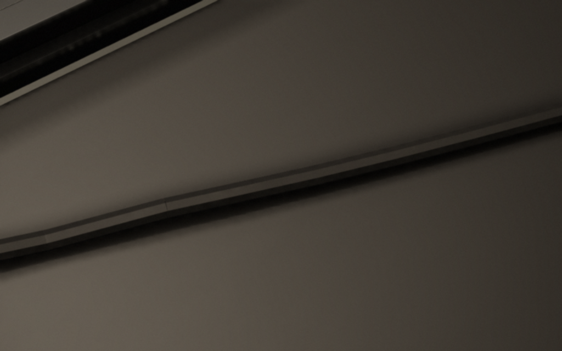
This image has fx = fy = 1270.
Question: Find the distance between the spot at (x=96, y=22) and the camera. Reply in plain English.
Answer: Seen from the camera, the spot at (x=96, y=22) lies at a depth of 39.9 centimeters.

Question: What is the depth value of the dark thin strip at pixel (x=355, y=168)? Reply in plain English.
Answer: From the look of it, the dark thin strip at pixel (x=355, y=168) is 38.2 centimeters from the camera.

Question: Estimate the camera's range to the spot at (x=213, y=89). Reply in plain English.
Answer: In camera coordinates, the spot at (x=213, y=89) has a depth of 39.8 centimeters.

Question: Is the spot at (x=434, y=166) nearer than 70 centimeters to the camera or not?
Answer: Yes.

